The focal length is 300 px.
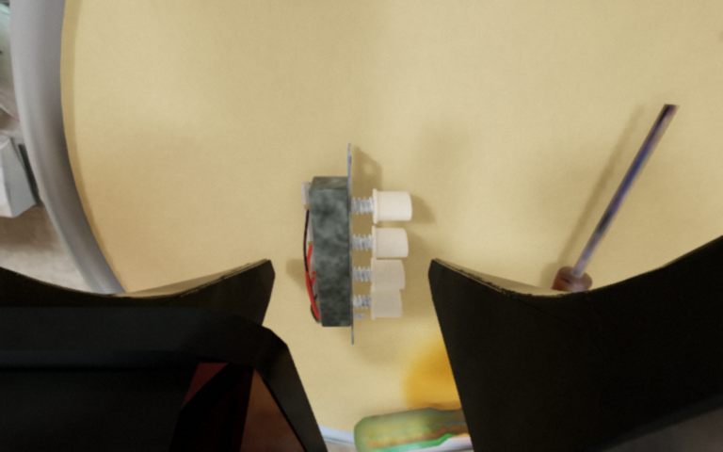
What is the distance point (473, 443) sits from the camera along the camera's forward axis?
3.62 inches

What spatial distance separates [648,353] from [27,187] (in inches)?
41.85

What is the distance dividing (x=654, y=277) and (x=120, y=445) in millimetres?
52

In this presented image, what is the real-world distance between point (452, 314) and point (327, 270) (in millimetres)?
54

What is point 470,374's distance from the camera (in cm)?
9.3

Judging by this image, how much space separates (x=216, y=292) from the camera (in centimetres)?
8.7

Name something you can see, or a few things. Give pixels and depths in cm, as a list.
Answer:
- brown screwdriver (567, 283): 13.7 cm
- grey push button switch block (325, 207): 11.4 cm

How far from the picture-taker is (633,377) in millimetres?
40

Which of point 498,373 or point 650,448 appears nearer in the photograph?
point 650,448

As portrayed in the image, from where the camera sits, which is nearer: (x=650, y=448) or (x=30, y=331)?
(x=30, y=331)

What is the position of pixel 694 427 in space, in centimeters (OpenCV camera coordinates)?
(4.1, 2.5, 3.7)

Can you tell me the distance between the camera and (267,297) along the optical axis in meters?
0.129

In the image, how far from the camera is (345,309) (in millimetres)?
142

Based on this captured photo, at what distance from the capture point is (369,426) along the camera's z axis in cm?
20.6

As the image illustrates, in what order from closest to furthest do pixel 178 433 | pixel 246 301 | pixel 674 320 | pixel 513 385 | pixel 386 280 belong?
pixel 178 433 < pixel 674 320 < pixel 513 385 < pixel 246 301 < pixel 386 280

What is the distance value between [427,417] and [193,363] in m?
0.228

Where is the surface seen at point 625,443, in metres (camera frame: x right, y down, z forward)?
(0.038, 0.031, 0.043)

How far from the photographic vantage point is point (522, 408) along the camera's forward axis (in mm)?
66
